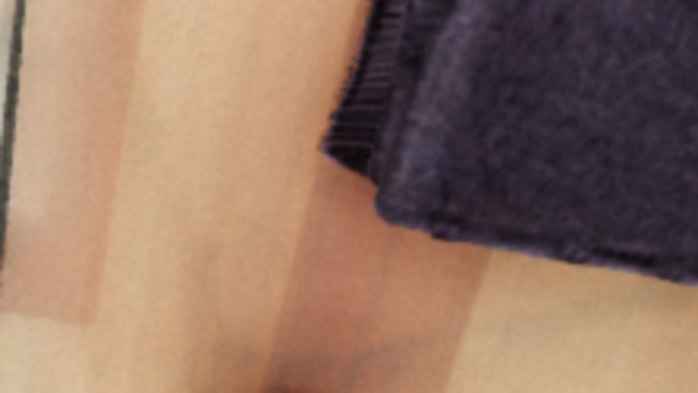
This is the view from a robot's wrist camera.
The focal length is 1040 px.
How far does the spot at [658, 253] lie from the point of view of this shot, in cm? 15.3 cm.
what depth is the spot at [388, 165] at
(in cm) 14.6 cm.
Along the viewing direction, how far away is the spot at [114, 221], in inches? 6.3 in.
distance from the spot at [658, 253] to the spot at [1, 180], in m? 0.618 m.
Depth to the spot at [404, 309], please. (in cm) 17.0 cm.
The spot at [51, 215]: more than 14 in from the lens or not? No.
